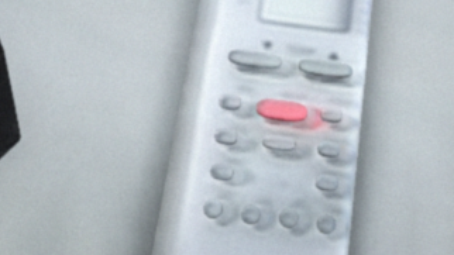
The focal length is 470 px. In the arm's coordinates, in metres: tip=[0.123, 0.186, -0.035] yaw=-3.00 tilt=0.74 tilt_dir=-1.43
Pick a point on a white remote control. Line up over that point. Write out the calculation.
White remote control: pixel (247, 99)
Where the gripper would land: (253, 147)
Offset right in the picture ≈ -0.002 m
Offset up in the picture ≈ 0.013 m
Picture right, in the arm's axes = (cos(yaw), sin(yaw)) = (cos(-3.00), sin(-3.00)) = (-0.990, -0.141)
Picture up, in the arm's axes = (-sin(yaw), cos(yaw)) = (0.141, -0.990)
Move = offset right × picture right + offset up × picture up = -0.002 × (-0.990, -0.141) + 0.013 × (0.141, -0.990) = (0.004, -0.013) m
Goal = tip + move = (0.123, 0.186) + (0.004, -0.013) = (0.127, 0.173) m
Distance to move = √(0.004² + (-0.013)²) = 0.014 m
Lined up before moving (within 0.02 m)? 0.014 < 0.02, so yes
